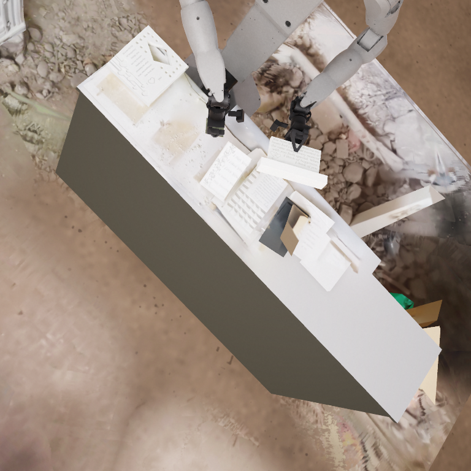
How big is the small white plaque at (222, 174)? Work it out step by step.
Real span ≈ 19.5 cm
Endpoints: (211, 192), (240, 150)
Span in pixels = √((240 - 211)² + (192 - 150)²) = 51 px
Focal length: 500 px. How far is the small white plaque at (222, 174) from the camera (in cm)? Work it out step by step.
Depth = focal length × real span / span in pixels = 500 × 19.5 / 51 = 191.2 cm
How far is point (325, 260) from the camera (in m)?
2.001
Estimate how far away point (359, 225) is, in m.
3.143
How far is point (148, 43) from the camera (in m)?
1.951
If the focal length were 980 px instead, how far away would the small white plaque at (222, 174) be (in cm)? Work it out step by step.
Depth = focal length × real span / span in pixels = 980 × 19.5 / 51 = 374.7 cm
